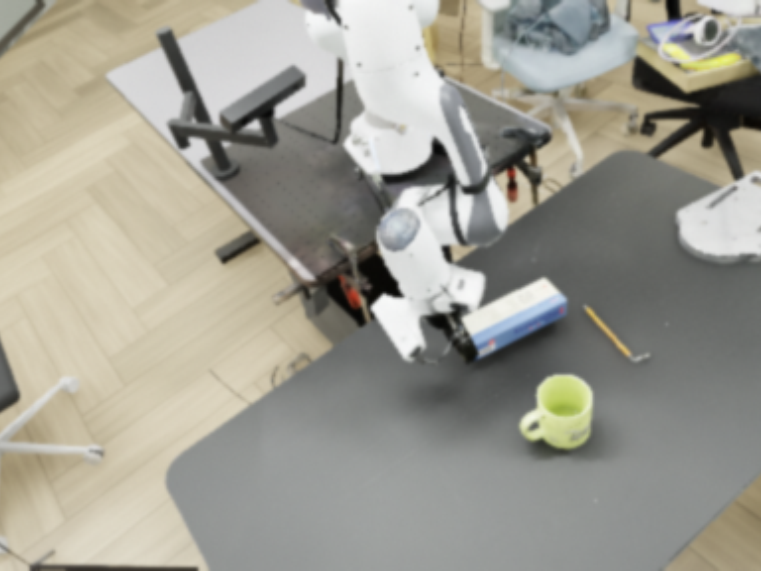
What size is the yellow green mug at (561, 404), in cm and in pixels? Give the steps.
Actual size ≈ 11.9 cm
Edge pixels: (551, 443), (569, 374)
Size in the image = √((569 - 551)² + (443 - 374)²) = 71 px
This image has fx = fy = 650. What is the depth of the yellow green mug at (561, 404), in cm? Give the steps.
Distance = focal length × actual size / size in the image = 650 × 11.9 / 71 = 108.9 cm
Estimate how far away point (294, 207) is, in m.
1.483
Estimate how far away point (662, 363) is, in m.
1.164
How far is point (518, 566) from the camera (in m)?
0.981
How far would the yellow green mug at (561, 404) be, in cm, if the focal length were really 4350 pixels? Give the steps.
Distance = focal length × actual size / size in the image = 4350 × 11.9 / 71 = 729.1 cm
